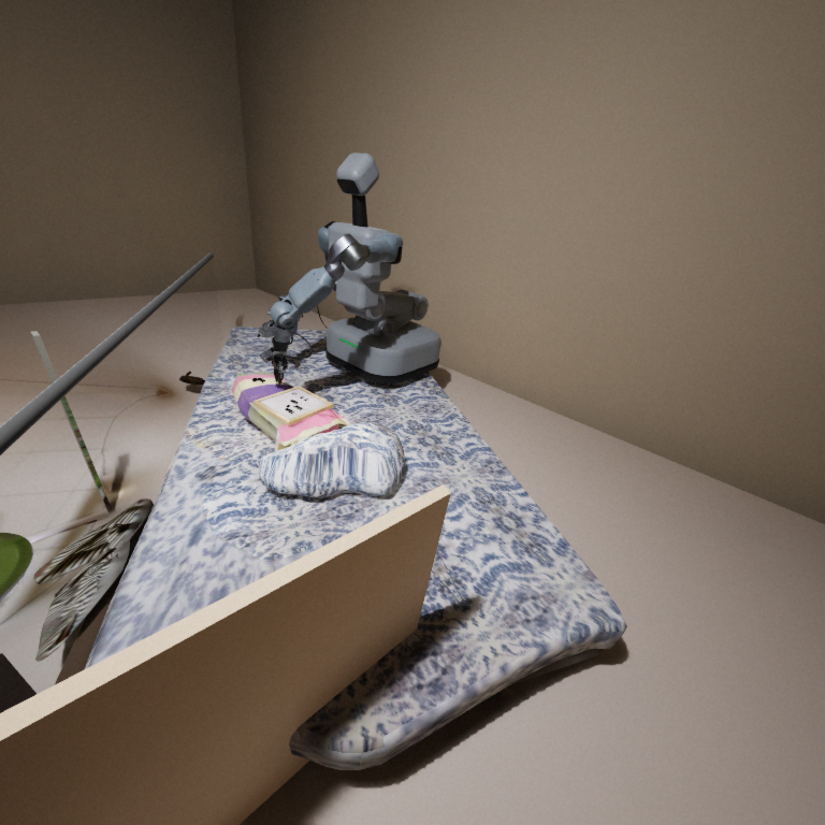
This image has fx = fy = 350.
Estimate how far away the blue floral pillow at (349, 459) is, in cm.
121.0
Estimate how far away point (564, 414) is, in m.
2.433
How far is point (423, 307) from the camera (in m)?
2.168
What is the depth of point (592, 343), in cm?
218.0
